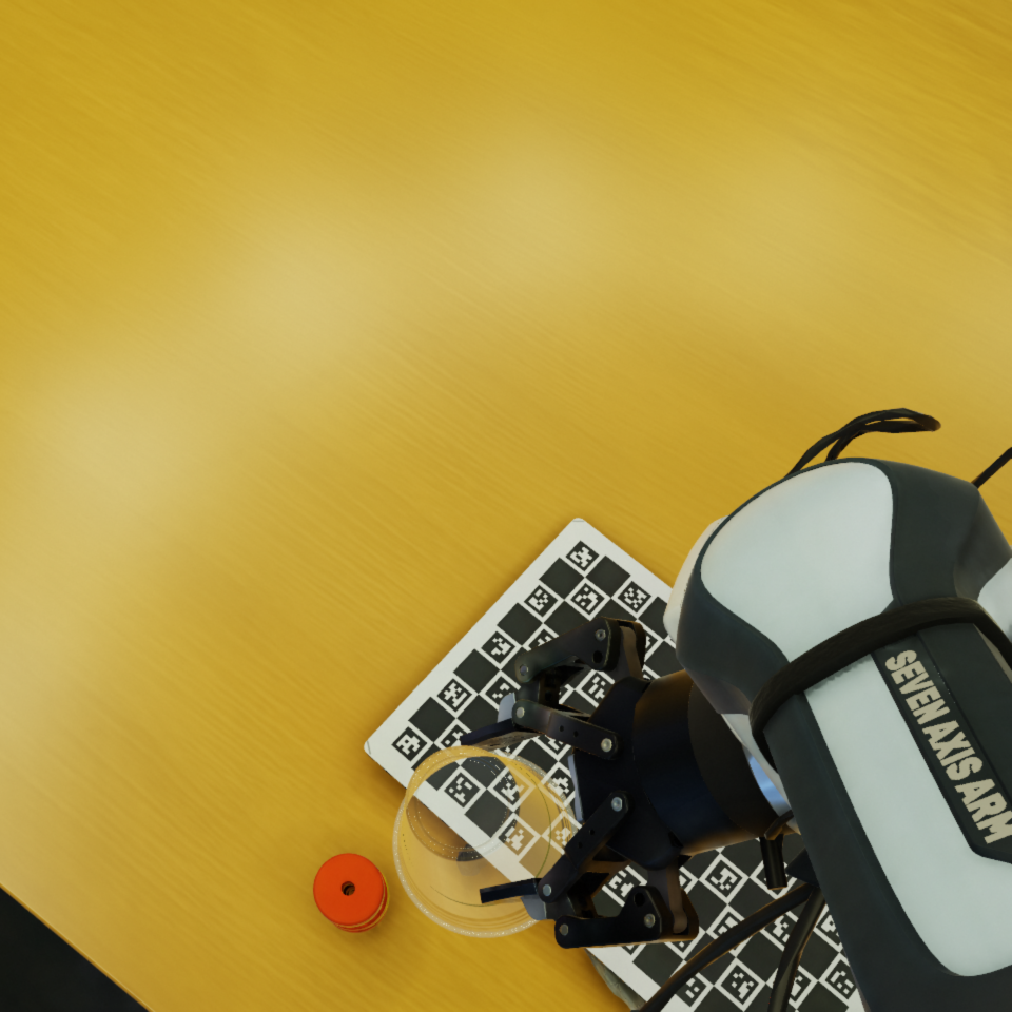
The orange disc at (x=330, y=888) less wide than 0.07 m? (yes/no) Yes.
